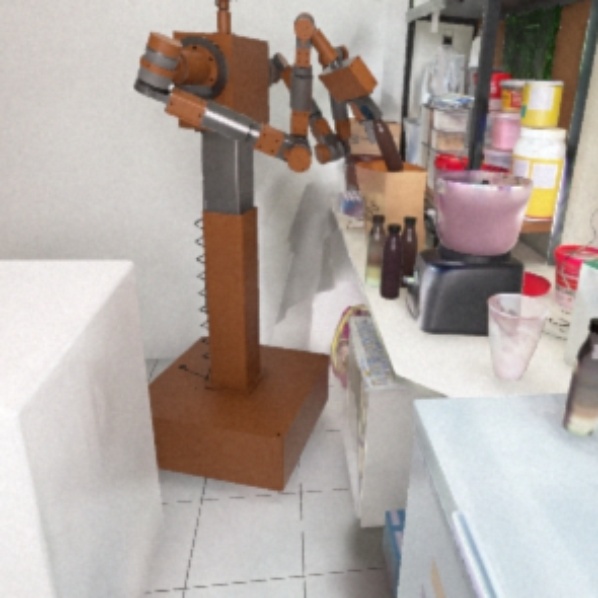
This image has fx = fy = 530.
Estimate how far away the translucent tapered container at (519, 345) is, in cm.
94.2
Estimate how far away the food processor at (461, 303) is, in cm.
109.3
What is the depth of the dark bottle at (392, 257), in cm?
127.7
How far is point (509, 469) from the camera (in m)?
0.72
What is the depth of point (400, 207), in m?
1.46
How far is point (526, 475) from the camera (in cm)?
70.9
